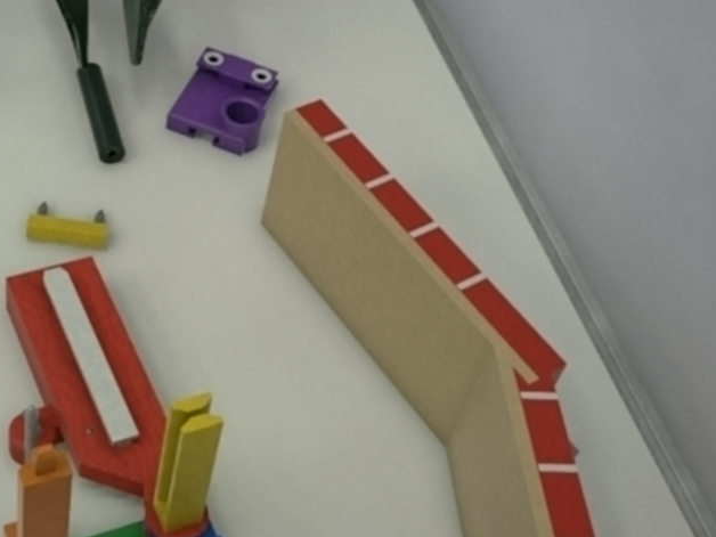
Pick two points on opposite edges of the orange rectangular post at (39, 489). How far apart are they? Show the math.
True size ≈ 2.7 cm
Edge pixels: (17, 488), (71, 492)
Size in pixels = √((71 − 17)² + (492 − 488)²) = 54 px
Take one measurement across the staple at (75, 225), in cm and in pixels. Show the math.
True size ≈ 5.4 cm
Edge pixels: (28, 219), (106, 229)
Size in pixels = √((106 − 28)² + (229 − 219)²) = 79 px
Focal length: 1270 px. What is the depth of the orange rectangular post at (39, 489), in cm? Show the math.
Distance from the camera = focal length × true size ÷ size in pixels = 1270 × 2.7 ÷ 54 = 63.5 cm
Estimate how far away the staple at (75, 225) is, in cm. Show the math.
Distance from the camera = focal length × true size ÷ size in pixels = 1270 × 5.4 ÷ 79 = 86.8 cm
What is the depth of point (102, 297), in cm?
80.3
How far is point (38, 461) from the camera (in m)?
0.582
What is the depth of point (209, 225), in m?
0.899
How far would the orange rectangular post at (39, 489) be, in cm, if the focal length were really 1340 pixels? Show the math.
Distance from the camera = focal length × true size ÷ size in pixels = 1340 × 2.7 ÷ 54 = 67.0 cm
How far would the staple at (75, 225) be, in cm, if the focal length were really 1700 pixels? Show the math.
Distance from the camera = focal length × true size ÷ size in pixels = 1700 × 5.4 ÷ 79 = 116.2 cm
